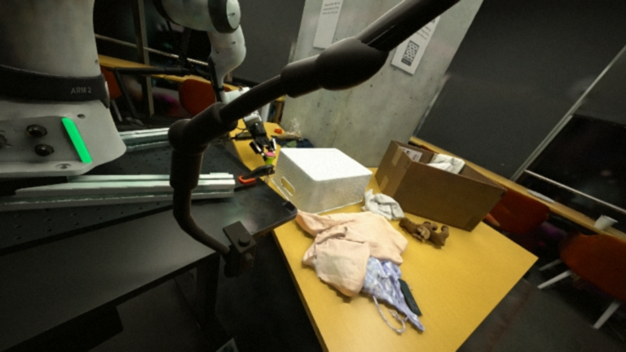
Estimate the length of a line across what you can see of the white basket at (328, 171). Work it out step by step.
Real size: about 44.7 cm
Opposite edges: (271, 181), (369, 181)
Size in the image = 369 - 271 = 98 px
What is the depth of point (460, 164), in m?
1.194
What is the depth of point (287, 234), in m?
0.645
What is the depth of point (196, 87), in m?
2.261
